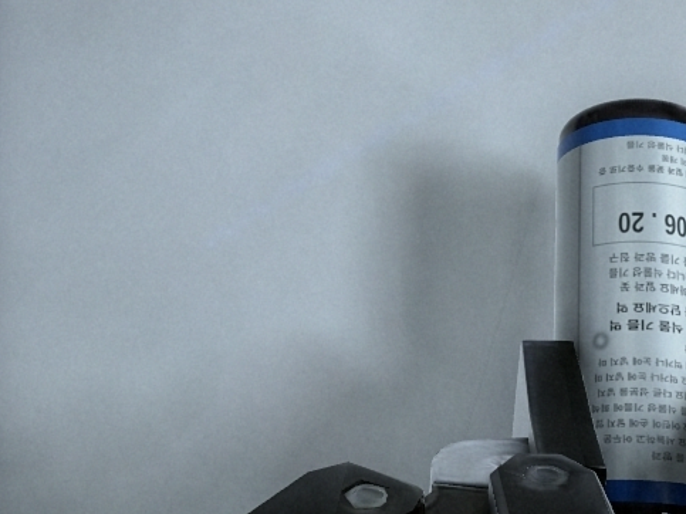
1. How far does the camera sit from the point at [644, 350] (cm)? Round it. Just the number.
16
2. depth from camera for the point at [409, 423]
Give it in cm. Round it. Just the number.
21
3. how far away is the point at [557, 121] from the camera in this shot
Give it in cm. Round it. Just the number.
22
